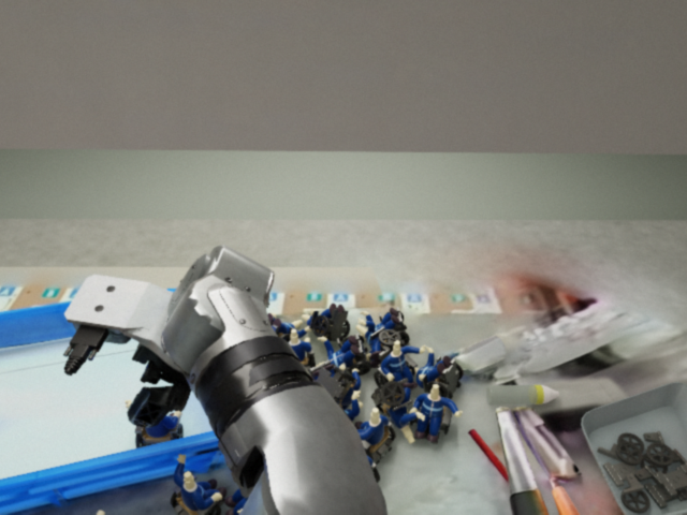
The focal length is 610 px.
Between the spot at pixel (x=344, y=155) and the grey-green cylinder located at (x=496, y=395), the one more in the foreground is the grey-green cylinder located at (x=496, y=395).
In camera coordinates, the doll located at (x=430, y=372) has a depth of 66.9 cm.
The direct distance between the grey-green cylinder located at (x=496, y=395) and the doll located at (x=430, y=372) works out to 7.4 cm.
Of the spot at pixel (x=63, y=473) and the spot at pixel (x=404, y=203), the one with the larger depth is the spot at pixel (x=404, y=203).
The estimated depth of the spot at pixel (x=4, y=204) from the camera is 98.4 cm.
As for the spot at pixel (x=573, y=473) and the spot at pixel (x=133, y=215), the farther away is the spot at pixel (x=133, y=215).
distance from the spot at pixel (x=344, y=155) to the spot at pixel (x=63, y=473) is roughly 74.0 cm
